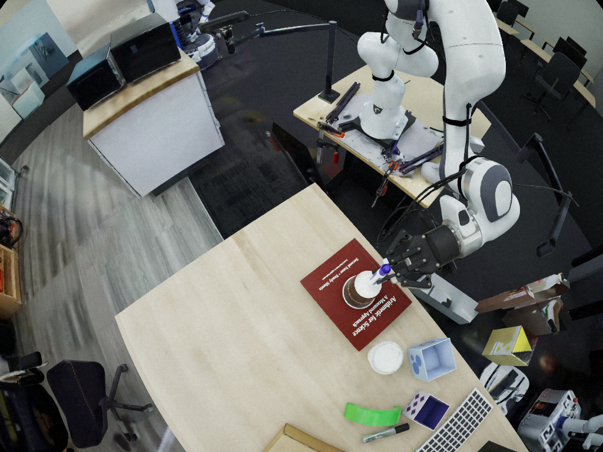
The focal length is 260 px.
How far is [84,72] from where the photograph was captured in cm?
93.9

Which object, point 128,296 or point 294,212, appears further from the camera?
point 128,296

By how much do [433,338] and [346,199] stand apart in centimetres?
130.0

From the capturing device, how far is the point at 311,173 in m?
1.777

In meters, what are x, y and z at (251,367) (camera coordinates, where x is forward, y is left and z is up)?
(0.597, 0.131, -0.374)

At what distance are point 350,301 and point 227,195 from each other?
1470 mm

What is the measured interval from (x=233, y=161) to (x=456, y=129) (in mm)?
1808

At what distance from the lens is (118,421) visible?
40.41 inches

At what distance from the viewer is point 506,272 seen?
1.527 m

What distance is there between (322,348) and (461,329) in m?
1.328

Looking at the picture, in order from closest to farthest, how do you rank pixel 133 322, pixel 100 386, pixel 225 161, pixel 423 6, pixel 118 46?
pixel 423 6, pixel 133 322, pixel 100 386, pixel 118 46, pixel 225 161

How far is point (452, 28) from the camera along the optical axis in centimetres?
26.7

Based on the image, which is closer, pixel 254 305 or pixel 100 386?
pixel 254 305

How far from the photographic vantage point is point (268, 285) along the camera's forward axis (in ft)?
2.269

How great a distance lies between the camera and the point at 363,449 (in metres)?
0.486

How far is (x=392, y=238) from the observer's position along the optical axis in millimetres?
1678

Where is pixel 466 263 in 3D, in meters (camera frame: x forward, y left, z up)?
(1.579, -1.193, -0.271)

